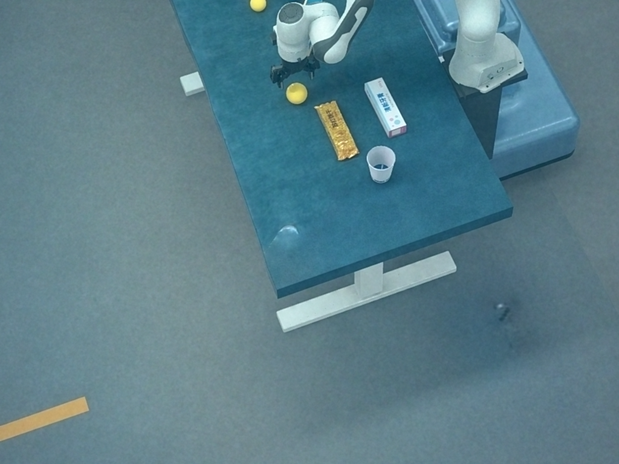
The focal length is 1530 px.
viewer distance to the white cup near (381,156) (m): 4.4
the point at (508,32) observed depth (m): 4.8
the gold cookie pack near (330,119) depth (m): 4.5
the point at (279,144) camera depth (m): 4.5
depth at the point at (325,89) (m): 4.6
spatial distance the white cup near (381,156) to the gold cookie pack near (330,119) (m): 0.2
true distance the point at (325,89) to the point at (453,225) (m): 0.6
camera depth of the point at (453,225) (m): 4.4
